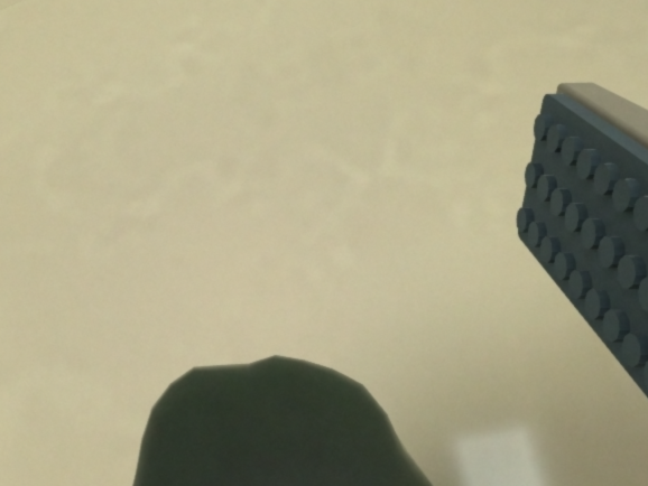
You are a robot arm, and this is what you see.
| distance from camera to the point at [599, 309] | 77 mm |
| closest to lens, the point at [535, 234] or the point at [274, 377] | the point at [535, 234] |
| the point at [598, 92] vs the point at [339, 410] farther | the point at [339, 410] |
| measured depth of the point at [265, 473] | 438 mm |
